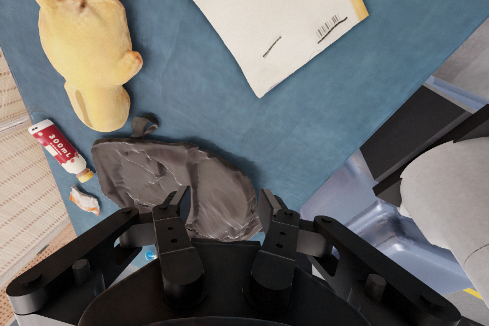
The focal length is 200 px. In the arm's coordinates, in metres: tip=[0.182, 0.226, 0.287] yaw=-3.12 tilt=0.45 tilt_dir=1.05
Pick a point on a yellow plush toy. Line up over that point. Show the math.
Yellow plush toy: at (97, 33)
Spot straight below the gripper: (260, 100)
Error right in the image: about -0.218 m
Error up in the image: about 0.088 m
Image right, in the arm's axes = (cos(yaw), sin(yaw)) = (cos(-3.12), sin(-3.12)) = (-1.000, -0.022)
Image up, in the arm's axes = (-sin(yaw), cos(yaw)) = (0.022, -1.000)
Move = error right * image right + error up * image up = -0.218 * (-1.000, -0.022) + 0.088 * (0.022, -1.000) = (0.220, -0.083) m
Goal = tip + move = (0.182, 0.226) + (0.220, -0.083) = (0.402, 0.143) m
Distance to move = sqrt(0.220^2 + (-0.083)^2) = 0.235 m
Lined up already (within 0.02 m)? 0.235 >= 0.02, so no
